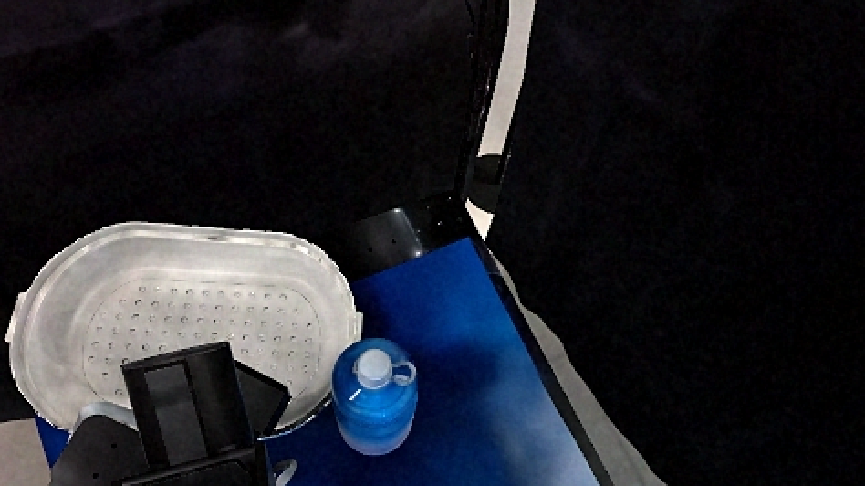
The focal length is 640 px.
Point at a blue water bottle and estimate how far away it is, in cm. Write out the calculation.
Location: (371, 439)
Opposite edges: (338, 427), (412, 422)
Span in pixels = √((412 - 338)² + (427 - 422)²) = 74 px
Real span ≈ 6.5 cm
Depth = focal length · real span / span in pixels = 640 · 6.5 / 74 = 56.2 cm
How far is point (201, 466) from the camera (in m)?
0.34
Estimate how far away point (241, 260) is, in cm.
70.1
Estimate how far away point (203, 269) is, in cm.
70.2
